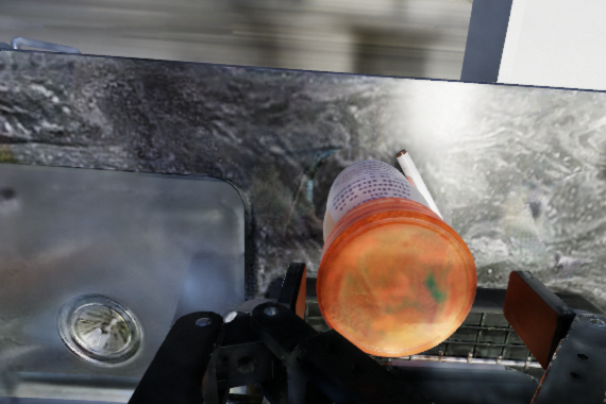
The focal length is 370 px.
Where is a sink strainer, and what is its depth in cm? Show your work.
Location: (114, 327)
Edge pixels: (71, 328), (128, 328)
Apparent span = 128 - 71 = 57 px
True span ~ 8.5 cm
Depth = focal length * true span / apparent span = 370 * 8.5 / 57 = 55.2 cm
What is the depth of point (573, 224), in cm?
33.2
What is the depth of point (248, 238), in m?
0.339
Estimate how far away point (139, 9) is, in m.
1.000
